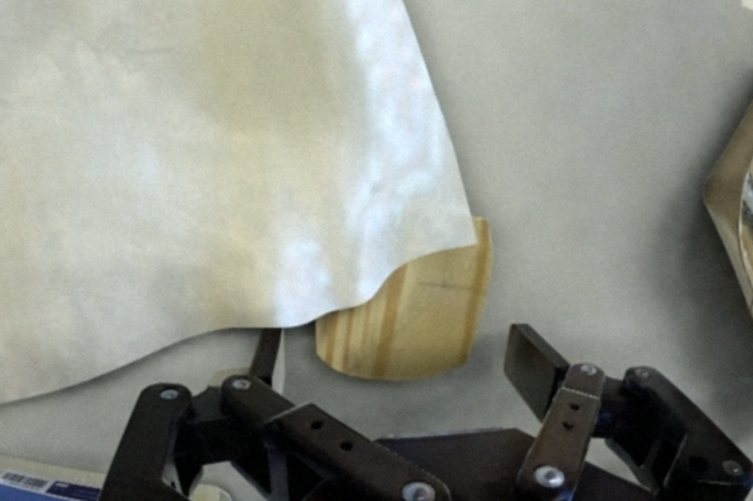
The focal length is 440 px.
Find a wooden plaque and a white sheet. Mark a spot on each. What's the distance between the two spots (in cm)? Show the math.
Wooden plaque: pixel (425, 311), depth ~ 15.9 cm
White sheet: pixel (209, 63), depth ~ 13.7 cm
Gap in the image plane ~ 11.6 cm
Depth gap = 15.9 - 13.7 = 2.2 cm
Distance = sqrt(gap in the image plane**2 + depth gap**2) = sqrt(11.6**2 + 2.2**2) = 11.8 cm
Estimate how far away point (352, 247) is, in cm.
14.4
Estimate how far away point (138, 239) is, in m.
0.148
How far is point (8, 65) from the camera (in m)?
0.131
